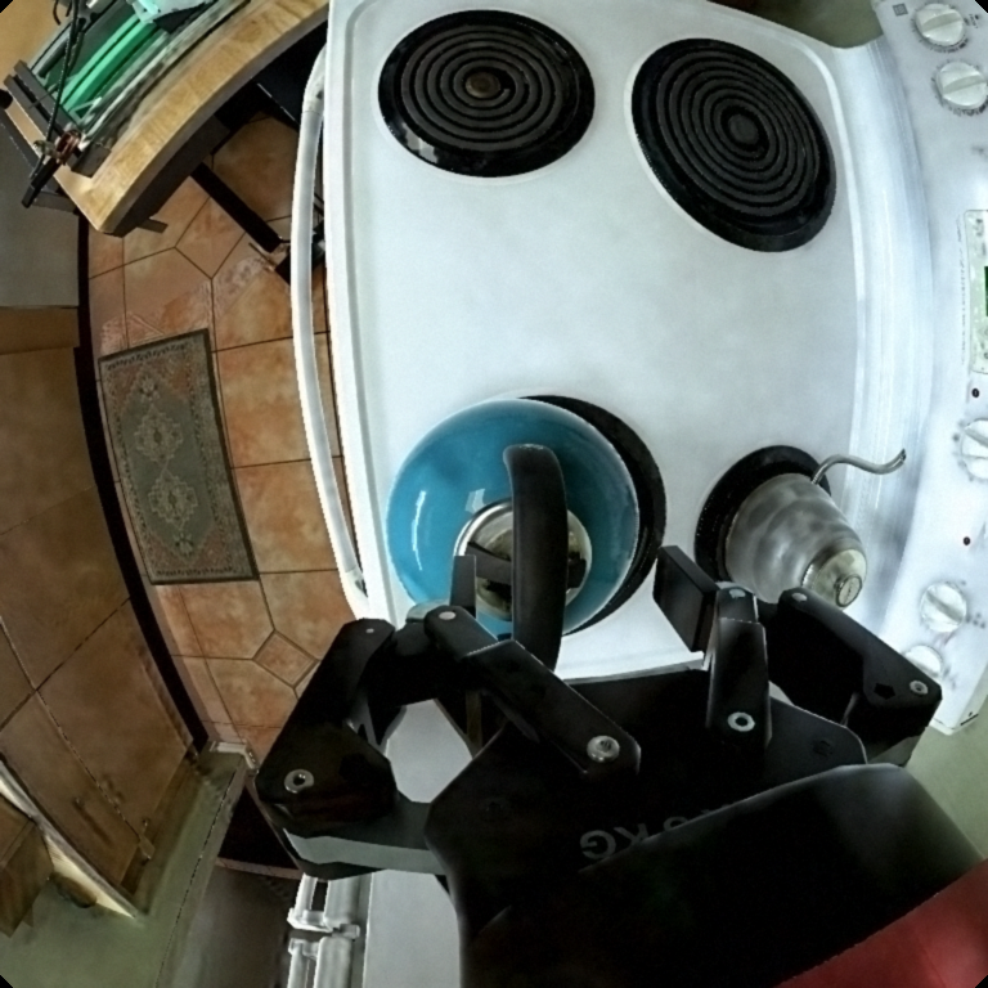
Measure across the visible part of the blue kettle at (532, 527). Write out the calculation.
True size ≈ 18.3 cm
Edge pixels: (401, 463), (626, 573)
Size in the image = √((626 - 401)² + (573 - 463)²) = 250 px
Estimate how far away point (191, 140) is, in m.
0.351
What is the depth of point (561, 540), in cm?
23.7
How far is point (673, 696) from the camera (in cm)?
8.5
